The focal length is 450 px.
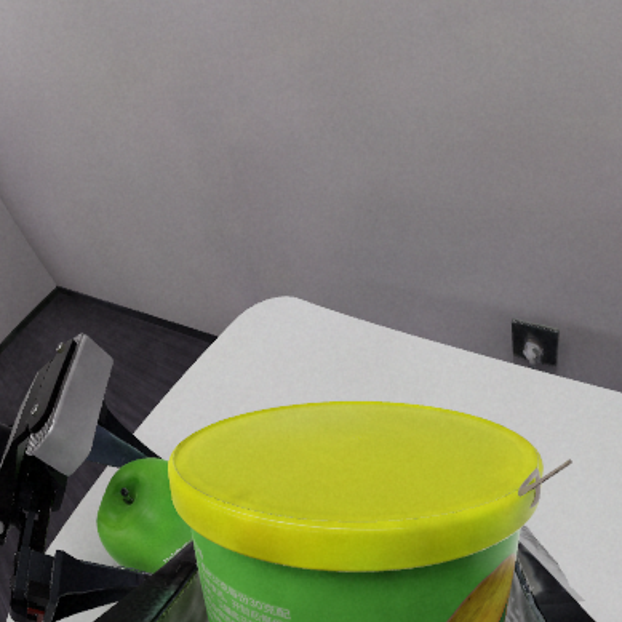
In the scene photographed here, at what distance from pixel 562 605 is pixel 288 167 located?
0.841 meters

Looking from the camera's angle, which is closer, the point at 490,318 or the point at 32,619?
the point at 32,619

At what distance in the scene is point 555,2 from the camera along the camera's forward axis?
1.212 ft

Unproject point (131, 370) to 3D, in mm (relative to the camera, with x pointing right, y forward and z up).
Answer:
(-769, 1806, -221)

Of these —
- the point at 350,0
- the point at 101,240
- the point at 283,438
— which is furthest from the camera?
the point at 101,240

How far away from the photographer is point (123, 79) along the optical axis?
95.3 cm

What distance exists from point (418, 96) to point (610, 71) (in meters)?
0.261

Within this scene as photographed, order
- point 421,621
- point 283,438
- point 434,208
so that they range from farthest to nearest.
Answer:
1. point 434,208
2. point 283,438
3. point 421,621

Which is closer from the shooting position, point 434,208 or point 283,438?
point 283,438

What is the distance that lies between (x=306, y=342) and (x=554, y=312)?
454 mm

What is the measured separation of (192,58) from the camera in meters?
0.781

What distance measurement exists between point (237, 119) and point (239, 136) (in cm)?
4.0

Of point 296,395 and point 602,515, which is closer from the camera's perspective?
point 602,515

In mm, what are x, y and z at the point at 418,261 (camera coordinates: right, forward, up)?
(186, 777, 91)

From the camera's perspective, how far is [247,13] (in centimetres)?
64.1

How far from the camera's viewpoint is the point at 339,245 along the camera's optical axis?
34.83 inches

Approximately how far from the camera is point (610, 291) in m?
0.548

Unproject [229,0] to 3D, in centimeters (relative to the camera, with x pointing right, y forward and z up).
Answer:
(-16.1, 64.0, 53.1)

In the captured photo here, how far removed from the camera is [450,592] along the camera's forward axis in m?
0.052

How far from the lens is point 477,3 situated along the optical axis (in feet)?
1.413

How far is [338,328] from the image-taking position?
0.411 metres

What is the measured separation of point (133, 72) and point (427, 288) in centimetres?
84.0

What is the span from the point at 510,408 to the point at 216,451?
0.832ft
